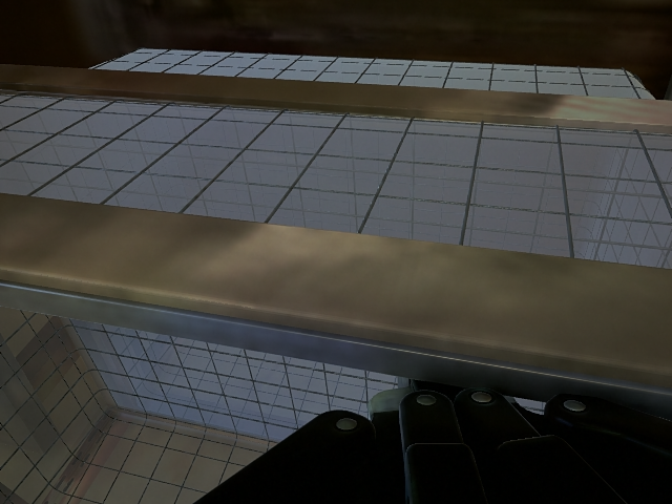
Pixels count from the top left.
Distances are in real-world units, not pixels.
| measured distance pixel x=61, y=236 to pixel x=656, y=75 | 76 cm |
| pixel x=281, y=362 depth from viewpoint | 46 cm |
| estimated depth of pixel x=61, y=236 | 17 cm |
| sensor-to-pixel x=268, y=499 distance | 9 cm |
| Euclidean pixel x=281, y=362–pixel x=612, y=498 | 39 cm |
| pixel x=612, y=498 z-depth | 9 cm |
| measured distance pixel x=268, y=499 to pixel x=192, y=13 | 85 cm |
